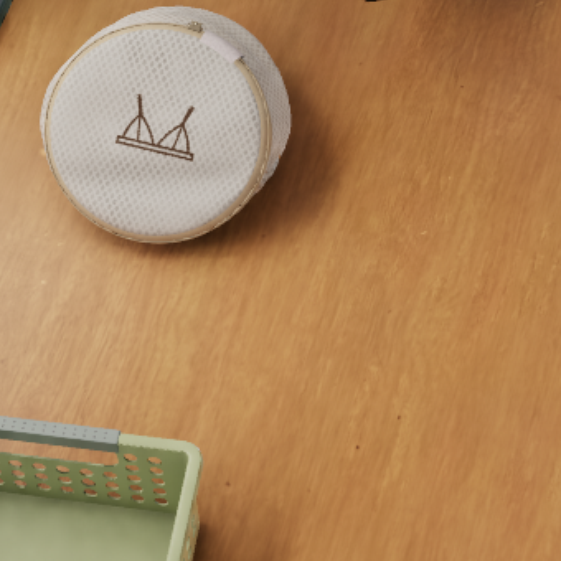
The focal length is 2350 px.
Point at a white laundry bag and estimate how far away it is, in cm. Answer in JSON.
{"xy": [218, 116], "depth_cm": 162.8}
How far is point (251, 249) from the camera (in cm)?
165.9
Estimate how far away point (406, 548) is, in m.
1.512
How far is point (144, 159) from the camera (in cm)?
164.2
